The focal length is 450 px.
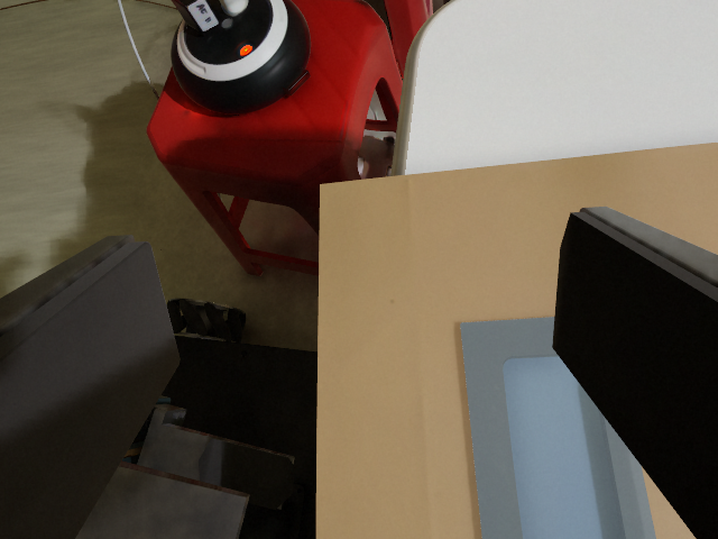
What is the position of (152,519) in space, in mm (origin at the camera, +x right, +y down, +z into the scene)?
(-64, 77, 138)

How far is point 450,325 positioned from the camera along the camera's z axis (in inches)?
6.67

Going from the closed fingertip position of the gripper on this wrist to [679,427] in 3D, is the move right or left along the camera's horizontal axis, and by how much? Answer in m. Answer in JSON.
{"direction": "right", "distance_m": 0.033}

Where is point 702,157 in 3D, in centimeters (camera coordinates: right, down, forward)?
(13.2, -4.3, 17.2)

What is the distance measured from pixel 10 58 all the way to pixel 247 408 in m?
1.435

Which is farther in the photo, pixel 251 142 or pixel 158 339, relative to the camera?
pixel 251 142

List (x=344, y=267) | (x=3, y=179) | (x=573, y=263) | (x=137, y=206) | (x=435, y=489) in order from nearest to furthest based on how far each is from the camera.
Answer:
(x=573, y=263), (x=435, y=489), (x=344, y=267), (x=137, y=206), (x=3, y=179)

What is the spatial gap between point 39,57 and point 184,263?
88.8cm

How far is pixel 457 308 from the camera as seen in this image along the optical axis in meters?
0.171

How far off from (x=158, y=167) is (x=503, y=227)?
1.173 metres

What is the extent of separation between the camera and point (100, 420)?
0.053m

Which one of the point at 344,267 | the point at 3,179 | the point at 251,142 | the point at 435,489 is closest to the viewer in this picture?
the point at 435,489

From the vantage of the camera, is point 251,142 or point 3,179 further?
point 3,179

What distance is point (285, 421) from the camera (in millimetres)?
666

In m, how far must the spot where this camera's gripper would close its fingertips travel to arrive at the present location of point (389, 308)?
0.103

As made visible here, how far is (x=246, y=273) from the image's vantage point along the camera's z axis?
40.77 inches

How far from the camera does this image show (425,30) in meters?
0.217

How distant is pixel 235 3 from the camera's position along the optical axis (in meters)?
0.544

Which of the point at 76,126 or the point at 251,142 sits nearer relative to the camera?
the point at 251,142

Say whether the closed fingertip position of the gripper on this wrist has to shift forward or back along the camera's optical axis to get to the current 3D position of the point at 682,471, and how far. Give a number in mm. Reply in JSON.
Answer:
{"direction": "back", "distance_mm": 27}

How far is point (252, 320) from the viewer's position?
999 millimetres

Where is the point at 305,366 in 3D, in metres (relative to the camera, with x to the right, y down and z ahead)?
(-0.082, 0.149, 0.685)

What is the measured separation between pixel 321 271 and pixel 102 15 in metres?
1.614

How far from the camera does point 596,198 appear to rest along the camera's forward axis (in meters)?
0.174

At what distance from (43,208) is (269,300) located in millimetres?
708

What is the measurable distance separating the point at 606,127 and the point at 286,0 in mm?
518

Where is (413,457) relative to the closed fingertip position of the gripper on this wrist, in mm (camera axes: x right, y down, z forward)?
(19, 63, 85)
